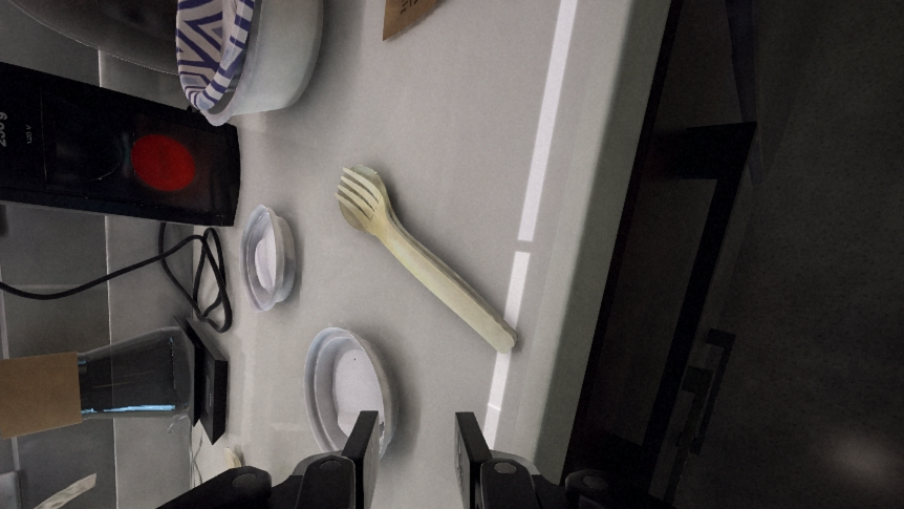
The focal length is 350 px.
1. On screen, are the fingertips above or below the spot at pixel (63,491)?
above
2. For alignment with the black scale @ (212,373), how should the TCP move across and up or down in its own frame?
left: 251 millimetres, then down: 54 millimetres
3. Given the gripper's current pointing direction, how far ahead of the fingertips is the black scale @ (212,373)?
298 millimetres
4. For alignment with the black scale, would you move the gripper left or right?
left
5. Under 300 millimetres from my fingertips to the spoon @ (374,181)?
yes
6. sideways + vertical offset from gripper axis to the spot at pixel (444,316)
right: 15 millimetres, then up: 41 millimetres
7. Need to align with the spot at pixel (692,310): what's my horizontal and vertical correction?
right: 155 millimetres, then up: 43 millimetres
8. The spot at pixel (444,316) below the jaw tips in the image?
no
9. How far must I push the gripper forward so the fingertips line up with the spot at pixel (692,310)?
67 millimetres
